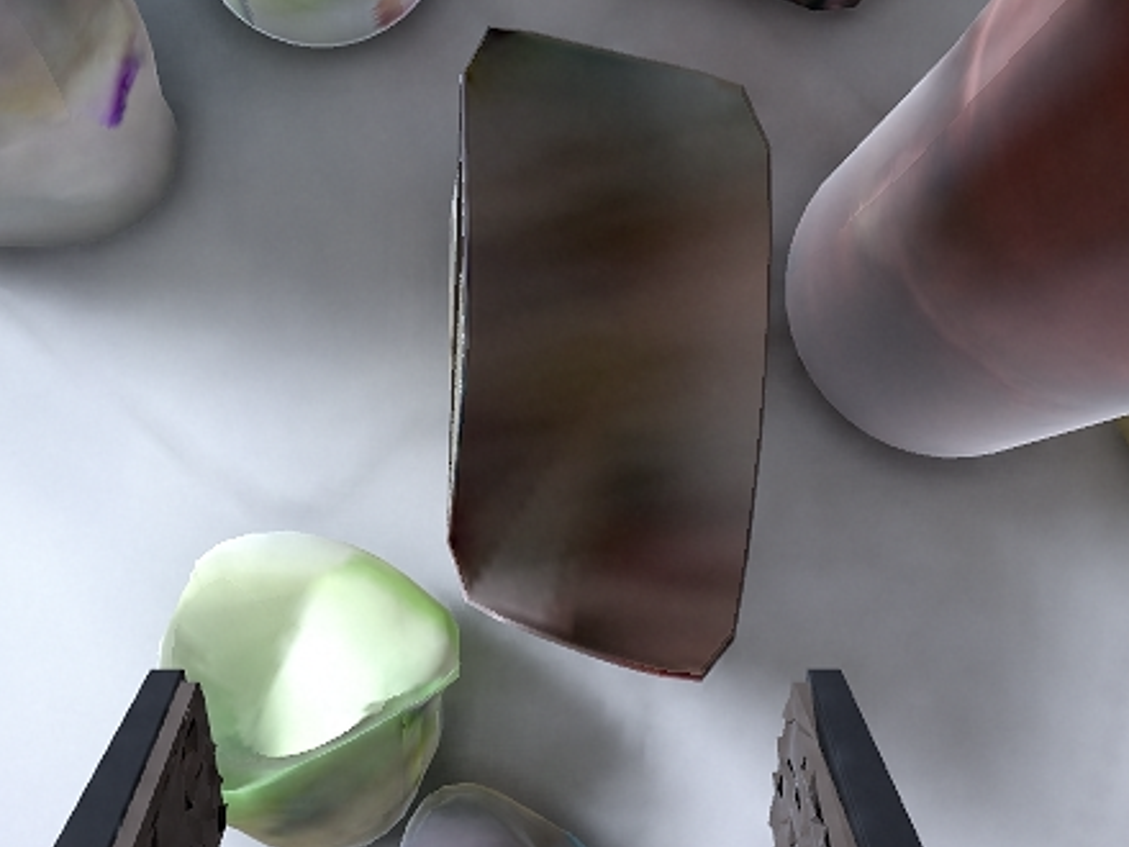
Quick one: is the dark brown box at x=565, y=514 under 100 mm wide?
yes
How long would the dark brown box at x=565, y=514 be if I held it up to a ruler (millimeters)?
87 mm
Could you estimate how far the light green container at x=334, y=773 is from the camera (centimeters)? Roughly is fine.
25 cm
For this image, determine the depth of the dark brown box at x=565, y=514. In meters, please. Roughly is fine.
0.17 m
